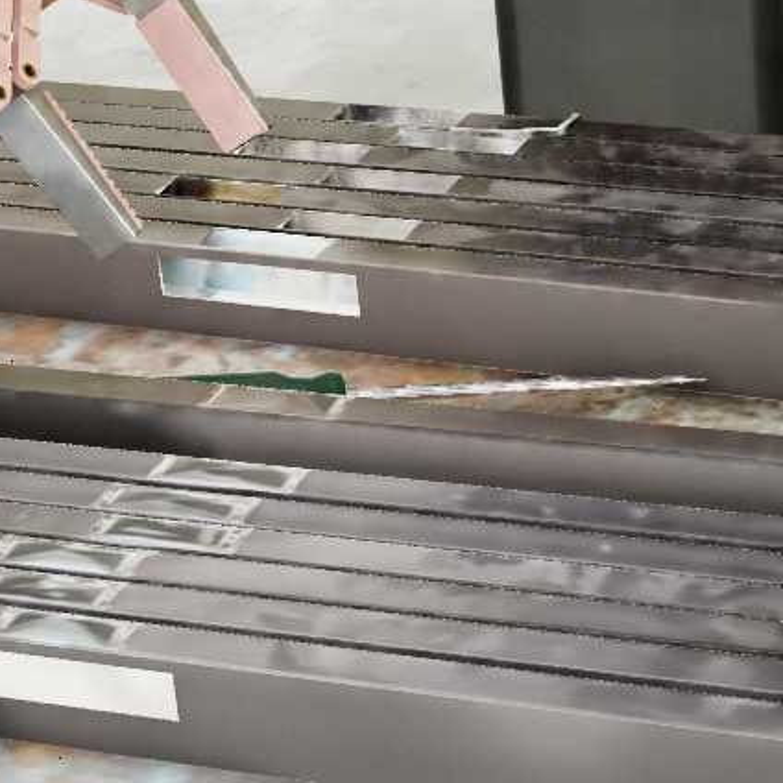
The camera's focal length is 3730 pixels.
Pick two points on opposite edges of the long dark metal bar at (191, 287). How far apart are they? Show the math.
Real size ≈ 4.1 cm
Endpoints: (187, 333), (197, 225)
Apparent size = √((197 - 187)² + (333 - 225)²) = 108 px
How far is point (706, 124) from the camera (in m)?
1.782
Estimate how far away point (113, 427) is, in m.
1.267
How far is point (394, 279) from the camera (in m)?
1.338
